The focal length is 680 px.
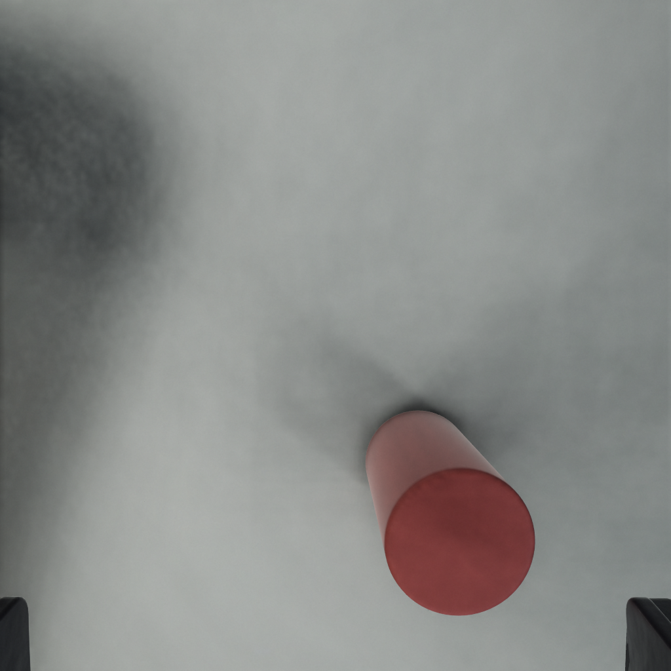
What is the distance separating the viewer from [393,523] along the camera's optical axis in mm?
129

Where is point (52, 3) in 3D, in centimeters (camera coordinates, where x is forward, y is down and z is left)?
(17.9, -8.7, 7.4)

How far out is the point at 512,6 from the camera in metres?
0.18

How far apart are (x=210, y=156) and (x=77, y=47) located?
0.146 ft

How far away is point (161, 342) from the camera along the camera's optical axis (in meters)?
0.19

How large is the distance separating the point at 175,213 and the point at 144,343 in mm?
36

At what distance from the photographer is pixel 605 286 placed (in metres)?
0.19

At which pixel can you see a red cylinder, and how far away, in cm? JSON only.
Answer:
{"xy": [424, 525], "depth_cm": 12.9}

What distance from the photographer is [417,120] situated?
183mm

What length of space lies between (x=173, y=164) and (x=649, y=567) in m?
0.17

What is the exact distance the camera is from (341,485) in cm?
19.0

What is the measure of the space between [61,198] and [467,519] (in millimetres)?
133

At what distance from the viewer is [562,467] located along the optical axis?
0.19m

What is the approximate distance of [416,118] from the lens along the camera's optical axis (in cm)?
18.3

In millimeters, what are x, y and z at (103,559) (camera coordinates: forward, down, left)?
(191, 63, 65)
